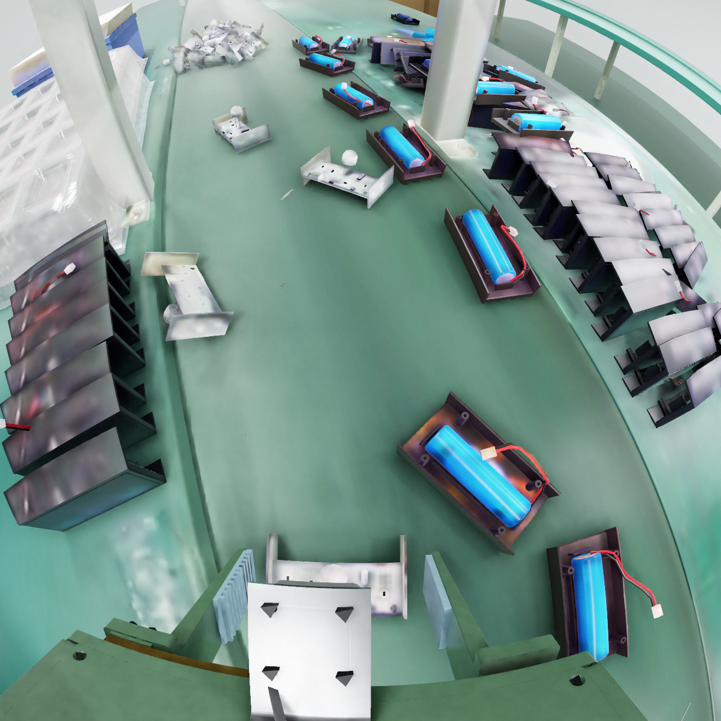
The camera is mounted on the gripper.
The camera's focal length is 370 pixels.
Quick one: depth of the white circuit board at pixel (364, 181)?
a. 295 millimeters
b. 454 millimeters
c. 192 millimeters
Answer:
a
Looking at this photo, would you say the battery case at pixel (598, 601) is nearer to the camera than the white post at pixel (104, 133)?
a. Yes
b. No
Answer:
a
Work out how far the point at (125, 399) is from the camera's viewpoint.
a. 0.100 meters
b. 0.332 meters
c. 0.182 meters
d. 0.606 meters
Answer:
c
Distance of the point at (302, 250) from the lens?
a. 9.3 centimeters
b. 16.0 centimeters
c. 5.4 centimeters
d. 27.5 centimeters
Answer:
d
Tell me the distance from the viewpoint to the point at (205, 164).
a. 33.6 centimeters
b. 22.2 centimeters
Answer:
a
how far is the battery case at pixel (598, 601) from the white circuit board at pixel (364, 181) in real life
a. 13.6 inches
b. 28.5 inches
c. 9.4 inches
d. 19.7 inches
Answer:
a
